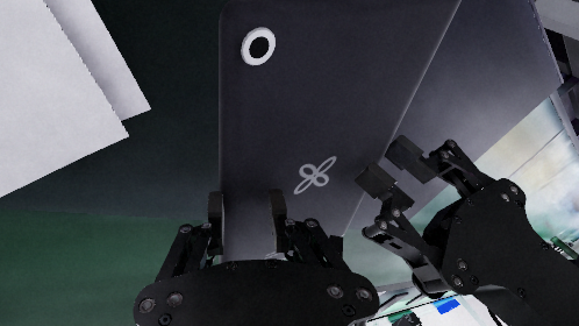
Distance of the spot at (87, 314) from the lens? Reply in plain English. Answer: The range from the camera to the spot at (87, 314) is 14.4 inches.
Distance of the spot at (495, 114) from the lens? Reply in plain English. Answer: The range from the camera to the spot at (495, 114) is 20.7 inches.
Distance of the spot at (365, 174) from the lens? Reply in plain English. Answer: The range from the camera to the spot at (365, 174) is 8.0 inches.
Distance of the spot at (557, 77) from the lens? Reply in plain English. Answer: The range from the camera to the spot at (557, 77) is 21.4 inches.
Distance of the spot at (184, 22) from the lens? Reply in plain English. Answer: The range from the camera to the spot at (184, 22) is 7.2 inches.
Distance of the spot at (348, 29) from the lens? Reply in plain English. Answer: The range from the camera to the spot at (348, 29) is 5.3 inches.
